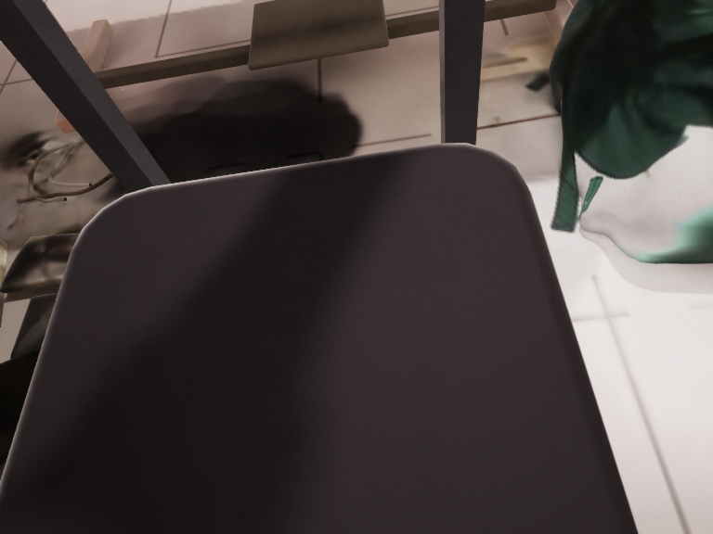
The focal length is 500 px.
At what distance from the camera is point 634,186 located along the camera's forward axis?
27.48 inches

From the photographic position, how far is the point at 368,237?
29.2 centimetres

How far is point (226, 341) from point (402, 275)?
0.102 m

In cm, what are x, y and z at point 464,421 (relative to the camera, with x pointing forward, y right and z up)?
(22.9, 5.0, -7.1)

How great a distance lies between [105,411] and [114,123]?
19.29 inches

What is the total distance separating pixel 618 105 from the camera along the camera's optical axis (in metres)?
0.740

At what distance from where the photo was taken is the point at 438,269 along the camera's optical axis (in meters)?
0.273

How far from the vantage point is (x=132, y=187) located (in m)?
0.717

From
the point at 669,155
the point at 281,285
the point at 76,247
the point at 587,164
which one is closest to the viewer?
the point at 281,285

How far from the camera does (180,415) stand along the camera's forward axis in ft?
0.825

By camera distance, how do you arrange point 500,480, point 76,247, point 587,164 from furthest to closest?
1. point 587,164
2. point 76,247
3. point 500,480

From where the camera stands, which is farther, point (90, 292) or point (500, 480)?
point (90, 292)

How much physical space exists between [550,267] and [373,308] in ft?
0.317

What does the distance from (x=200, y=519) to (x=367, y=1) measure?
1087 mm

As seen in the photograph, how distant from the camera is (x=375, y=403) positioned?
0.239m

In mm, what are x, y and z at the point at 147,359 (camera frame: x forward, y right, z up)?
(272, -114, -50)

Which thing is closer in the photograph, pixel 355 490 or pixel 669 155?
pixel 355 490

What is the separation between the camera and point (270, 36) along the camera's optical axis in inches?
41.37

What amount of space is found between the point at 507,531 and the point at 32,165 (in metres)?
1.207

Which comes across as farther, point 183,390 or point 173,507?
point 183,390

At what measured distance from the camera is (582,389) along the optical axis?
9.02 inches

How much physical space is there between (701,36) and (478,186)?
621 millimetres

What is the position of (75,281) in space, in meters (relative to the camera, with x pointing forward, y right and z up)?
(0.308, -0.174, -0.009)
